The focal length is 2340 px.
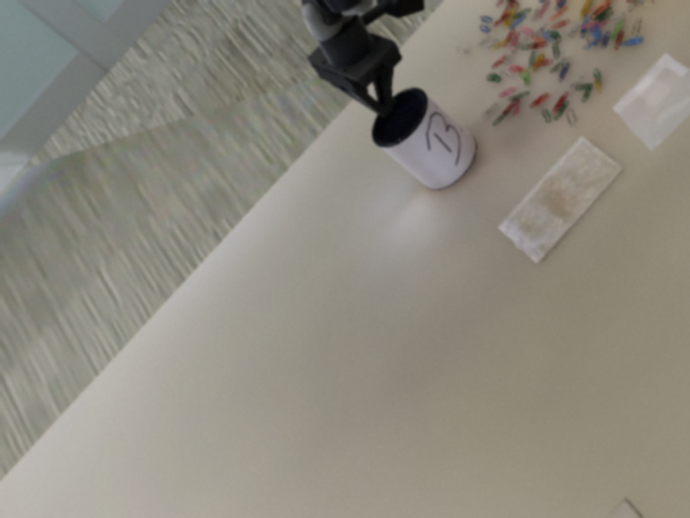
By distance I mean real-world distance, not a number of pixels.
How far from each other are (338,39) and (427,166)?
0.689ft

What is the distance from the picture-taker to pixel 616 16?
2.779 metres

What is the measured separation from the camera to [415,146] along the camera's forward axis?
9.121 feet

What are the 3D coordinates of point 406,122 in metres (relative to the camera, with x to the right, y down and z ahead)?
(0.075, -0.167, 2.854)

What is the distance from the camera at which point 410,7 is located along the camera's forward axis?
108.03 inches

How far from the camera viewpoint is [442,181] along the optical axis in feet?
9.256

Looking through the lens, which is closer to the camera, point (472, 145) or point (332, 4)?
point (332, 4)

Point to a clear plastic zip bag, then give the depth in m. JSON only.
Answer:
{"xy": [572, 198], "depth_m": 2.654}

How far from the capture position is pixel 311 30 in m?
2.670

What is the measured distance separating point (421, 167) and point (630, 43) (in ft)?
0.948

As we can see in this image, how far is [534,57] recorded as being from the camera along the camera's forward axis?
285.2 centimetres

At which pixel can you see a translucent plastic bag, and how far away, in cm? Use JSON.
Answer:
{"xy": [646, 97], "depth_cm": 262.3}

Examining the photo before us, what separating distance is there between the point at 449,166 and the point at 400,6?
207mm

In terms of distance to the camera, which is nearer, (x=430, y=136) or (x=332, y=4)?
(x=332, y=4)

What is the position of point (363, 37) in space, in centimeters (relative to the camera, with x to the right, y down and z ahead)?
(2.1, -25.6, 270.5)

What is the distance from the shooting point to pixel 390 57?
2.707m

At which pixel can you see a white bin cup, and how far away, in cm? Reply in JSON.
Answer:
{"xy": [423, 140], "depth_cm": 277.9}

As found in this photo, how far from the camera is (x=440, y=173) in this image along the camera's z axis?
281.1 cm

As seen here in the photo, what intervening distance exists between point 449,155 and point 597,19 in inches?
9.50
